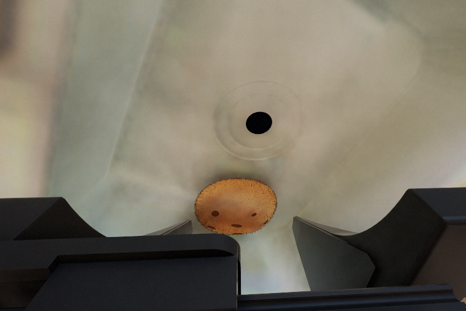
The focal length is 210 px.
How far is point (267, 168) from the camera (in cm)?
16.5
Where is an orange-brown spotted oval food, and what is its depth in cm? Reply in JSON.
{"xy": [232, 206], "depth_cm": 13.4}
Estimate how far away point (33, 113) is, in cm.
6.8
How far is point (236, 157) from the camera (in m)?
0.157
